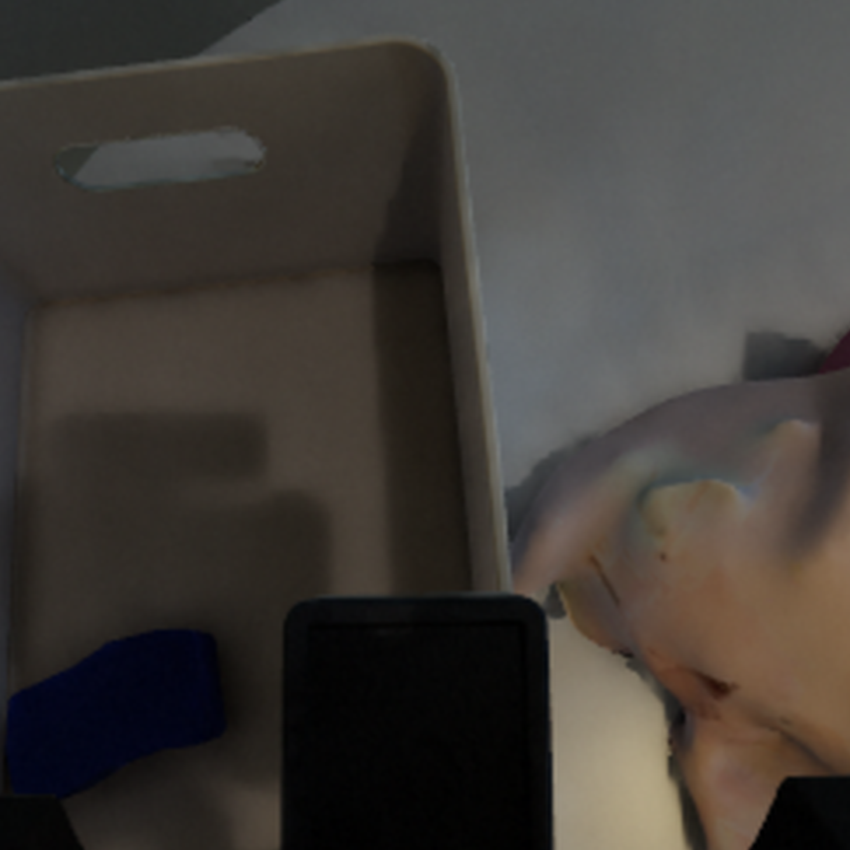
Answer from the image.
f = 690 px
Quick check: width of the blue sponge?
around 6.1 cm
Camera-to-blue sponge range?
around 36.3 cm
